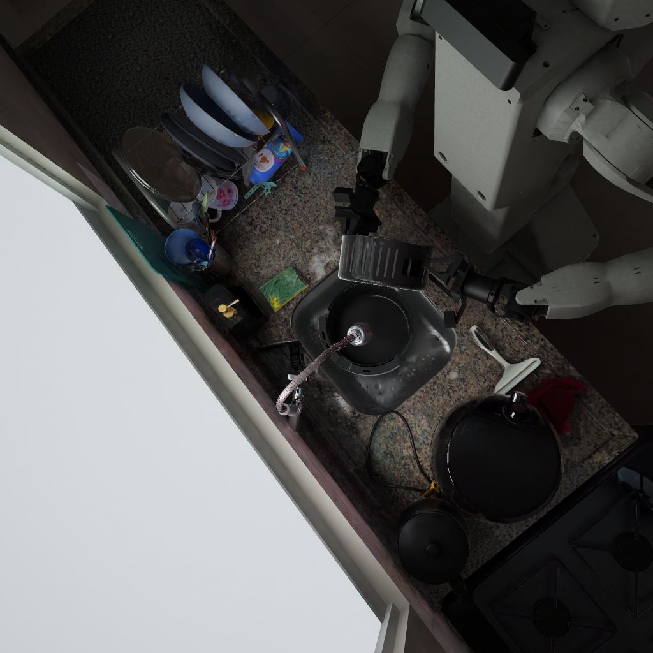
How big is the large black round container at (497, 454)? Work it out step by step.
Real size ≈ 25.0 cm
Edge pixels: (489, 392), (504, 524)
Apparent size = √((504 - 489)² + (524 - 392)²) = 133 px
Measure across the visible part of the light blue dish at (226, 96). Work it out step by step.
Real size ≈ 18.3 cm
Edge pixels: (202, 75), (261, 134)
Apparent size = √((261 - 202)² + (134 - 75)²) = 83 px
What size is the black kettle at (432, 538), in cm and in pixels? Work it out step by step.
Real size ≈ 18.8 cm
Edge pixels: (429, 584), (436, 498)
Apparent size = √((436 - 429)² + (584 - 498)²) = 86 px
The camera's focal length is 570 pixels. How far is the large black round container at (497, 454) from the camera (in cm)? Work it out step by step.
Depth = focal length · real size / apparent size = 570 · 25.0 / 133 = 107.1 cm
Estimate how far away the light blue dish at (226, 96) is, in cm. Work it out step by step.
Depth = focal length · real size / apparent size = 570 · 18.3 / 83 = 125.7 cm
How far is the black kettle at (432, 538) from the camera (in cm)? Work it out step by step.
Depth = focal length · real size / apparent size = 570 · 18.8 / 86 = 124.6 cm
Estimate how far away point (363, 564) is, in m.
1.134
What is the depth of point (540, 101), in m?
0.856
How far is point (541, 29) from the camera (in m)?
0.818
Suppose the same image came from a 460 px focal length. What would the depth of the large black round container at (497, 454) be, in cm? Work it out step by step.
Depth = focal length · real size / apparent size = 460 · 25.0 / 133 = 86.5 cm
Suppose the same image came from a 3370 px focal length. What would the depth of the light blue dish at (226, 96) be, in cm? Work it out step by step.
Depth = focal length · real size / apparent size = 3370 · 18.3 / 83 = 743.0 cm
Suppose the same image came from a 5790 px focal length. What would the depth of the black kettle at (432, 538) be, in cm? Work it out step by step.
Depth = focal length · real size / apparent size = 5790 · 18.8 / 86 = 1265.7 cm
